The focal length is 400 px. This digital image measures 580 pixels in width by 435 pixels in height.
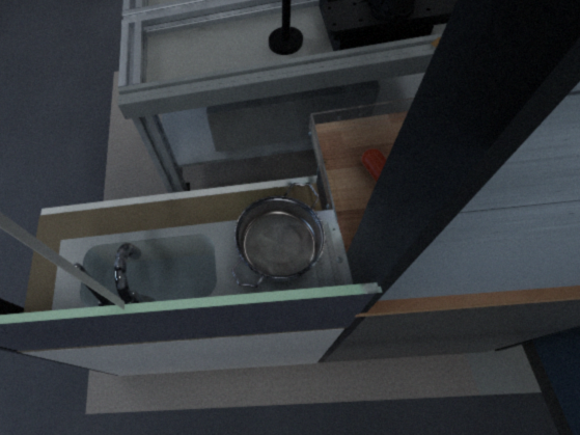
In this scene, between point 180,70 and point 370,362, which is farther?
point 370,362

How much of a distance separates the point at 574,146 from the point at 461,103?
60 millimetres

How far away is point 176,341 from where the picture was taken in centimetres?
53.6

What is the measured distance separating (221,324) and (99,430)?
0.628 metres

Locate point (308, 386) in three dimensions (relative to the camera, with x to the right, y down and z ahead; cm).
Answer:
(2.0, 35.4, 92.7)

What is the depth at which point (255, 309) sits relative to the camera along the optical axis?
0.411 m

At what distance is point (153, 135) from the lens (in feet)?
2.473

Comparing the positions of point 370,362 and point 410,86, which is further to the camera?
point 410,86

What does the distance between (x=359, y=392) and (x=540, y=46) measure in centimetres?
88.6

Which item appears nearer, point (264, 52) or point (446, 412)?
point (264, 52)

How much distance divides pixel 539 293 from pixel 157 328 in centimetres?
40.5

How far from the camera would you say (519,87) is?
6.34 inches

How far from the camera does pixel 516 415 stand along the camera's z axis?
93.9 cm

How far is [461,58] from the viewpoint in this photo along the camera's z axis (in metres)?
0.192

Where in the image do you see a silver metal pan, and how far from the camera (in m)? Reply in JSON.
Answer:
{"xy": [264, 233], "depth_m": 0.486}

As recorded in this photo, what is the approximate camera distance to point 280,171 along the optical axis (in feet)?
3.741

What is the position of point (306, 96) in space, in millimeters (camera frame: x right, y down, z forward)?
(21, -250, 828)

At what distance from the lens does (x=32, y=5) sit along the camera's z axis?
56.29 inches
